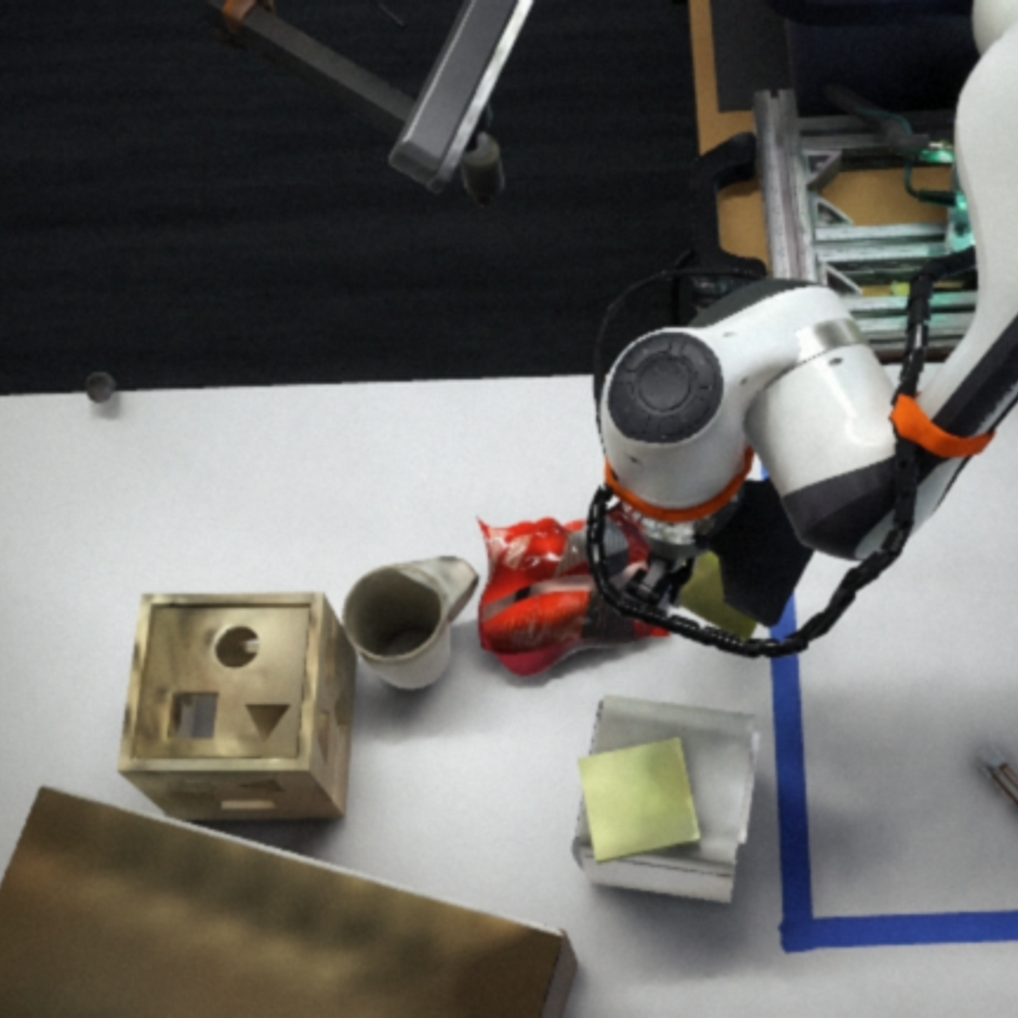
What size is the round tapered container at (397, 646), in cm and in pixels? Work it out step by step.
Physical size ≈ 9.9 cm
Opposite edges: (379, 673), (424, 558)
Size in pixels = √((424 - 379)² + (673 - 558)²) = 123 px
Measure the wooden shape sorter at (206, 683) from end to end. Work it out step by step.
Physical size ≈ 11.9 cm
Opposite edges: (146, 683), (303, 683)
Size in pixels = 303 - 146 = 157 px
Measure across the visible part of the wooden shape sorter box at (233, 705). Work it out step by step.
Physical size ≈ 18.6 cm
Opposite edges: (125, 705), (352, 705)
Size in pixels = 352 - 125 = 227 px
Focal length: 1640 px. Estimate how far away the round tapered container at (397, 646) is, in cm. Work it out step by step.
Distance = focal length × physical size / size in pixels = 1640 × 9.9 / 123 = 132.0 cm
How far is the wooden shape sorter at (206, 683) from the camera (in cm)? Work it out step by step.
Distance = focal length × physical size / size in pixels = 1640 × 11.9 / 157 = 124.3 cm
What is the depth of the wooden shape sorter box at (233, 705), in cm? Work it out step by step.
Distance = focal length × physical size / size in pixels = 1640 × 18.6 / 227 = 134.4 cm
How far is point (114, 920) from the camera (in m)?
1.162
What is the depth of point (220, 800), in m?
1.275
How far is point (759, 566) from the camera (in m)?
1.102
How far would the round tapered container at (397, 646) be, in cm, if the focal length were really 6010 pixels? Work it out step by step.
Distance = focal length × physical size / size in pixels = 6010 × 9.9 / 123 = 483.7 cm
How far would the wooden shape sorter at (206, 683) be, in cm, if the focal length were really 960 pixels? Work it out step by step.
Distance = focal length × physical size / size in pixels = 960 × 11.9 / 157 = 72.8 cm
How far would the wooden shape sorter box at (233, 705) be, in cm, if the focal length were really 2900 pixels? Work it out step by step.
Distance = focal length × physical size / size in pixels = 2900 × 18.6 / 227 = 237.6 cm
